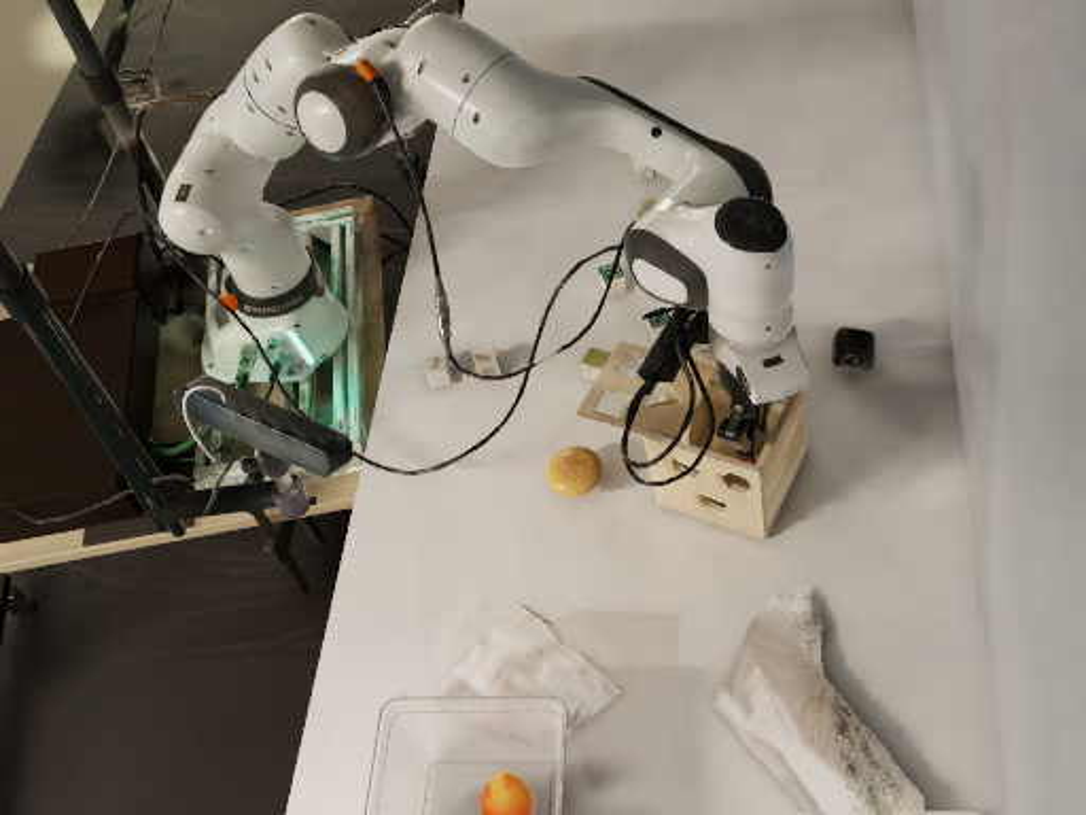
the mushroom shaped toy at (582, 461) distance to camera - 1.60 metres
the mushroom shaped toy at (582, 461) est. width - 0.07 metres
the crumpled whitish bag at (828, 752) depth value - 1.36 metres
